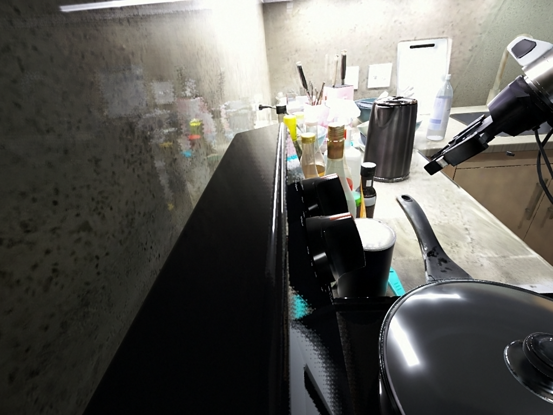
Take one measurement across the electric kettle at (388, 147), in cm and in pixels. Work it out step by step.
True span ≈ 24.2 cm
Edges: (384, 178), (396, 96)
Span in the image = √((396 - 384)² + (178 - 96)²) = 83 px
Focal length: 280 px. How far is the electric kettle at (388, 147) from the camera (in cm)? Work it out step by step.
Distance = focal length × true span / span in the image = 280 × 24.2 / 83 = 81.6 cm
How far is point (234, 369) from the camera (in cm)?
8.1
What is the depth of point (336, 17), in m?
1.437
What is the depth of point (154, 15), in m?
0.251
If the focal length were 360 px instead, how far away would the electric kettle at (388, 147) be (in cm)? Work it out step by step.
Distance = focal length × true span / span in the image = 360 × 24.2 / 83 = 105.0 cm
